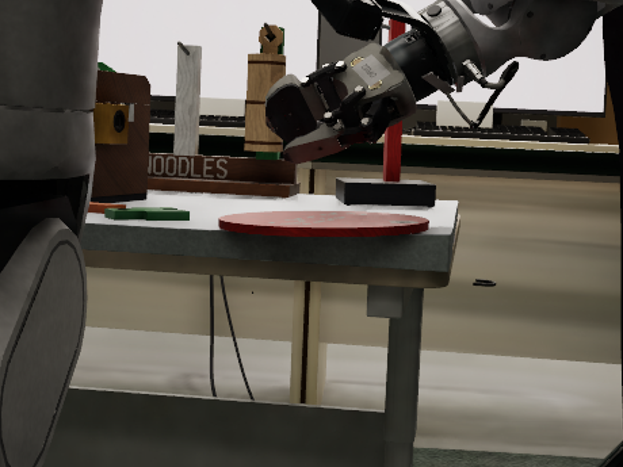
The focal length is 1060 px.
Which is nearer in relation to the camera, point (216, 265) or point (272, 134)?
point (216, 265)

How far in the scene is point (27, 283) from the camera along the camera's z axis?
2.069 feet

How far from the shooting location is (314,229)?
31.13 inches

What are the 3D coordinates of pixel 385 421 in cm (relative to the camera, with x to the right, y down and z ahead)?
(8.3, 21.1, 119.7)

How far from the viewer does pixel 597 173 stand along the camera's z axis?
6.602 ft

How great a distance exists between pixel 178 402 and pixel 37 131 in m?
0.72

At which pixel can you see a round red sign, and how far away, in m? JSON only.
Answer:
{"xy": [386, 224], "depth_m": 0.827}

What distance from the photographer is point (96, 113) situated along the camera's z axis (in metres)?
1.02

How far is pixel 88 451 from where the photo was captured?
1.29 m

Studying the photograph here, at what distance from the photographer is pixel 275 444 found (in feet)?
4.13

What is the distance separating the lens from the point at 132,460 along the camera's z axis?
1287 mm

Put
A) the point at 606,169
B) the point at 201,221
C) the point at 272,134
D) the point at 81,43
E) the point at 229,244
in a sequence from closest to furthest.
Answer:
the point at 81,43
the point at 229,244
the point at 201,221
the point at 272,134
the point at 606,169

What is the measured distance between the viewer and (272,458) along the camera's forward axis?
1260 millimetres

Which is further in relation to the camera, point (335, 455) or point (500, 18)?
point (335, 455)

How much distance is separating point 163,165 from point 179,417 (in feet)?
0.99

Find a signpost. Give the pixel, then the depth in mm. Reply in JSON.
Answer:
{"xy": [351, 195], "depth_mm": 1149}

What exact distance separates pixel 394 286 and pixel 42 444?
0.31 m

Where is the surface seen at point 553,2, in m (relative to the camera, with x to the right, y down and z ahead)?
(0.197, -0.188, 0.856)

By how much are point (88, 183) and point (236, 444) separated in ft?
2.04

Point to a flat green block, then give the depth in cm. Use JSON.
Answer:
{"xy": [168, 211], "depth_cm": 90.7}
